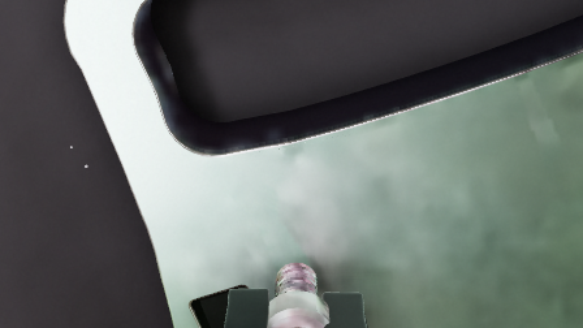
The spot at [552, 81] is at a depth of 161 mm.
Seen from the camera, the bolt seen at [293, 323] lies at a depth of 145 mm.
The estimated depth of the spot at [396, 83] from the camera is 179 mm.
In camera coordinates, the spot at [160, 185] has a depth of 168 mm.
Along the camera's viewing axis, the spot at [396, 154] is 166 mm out.
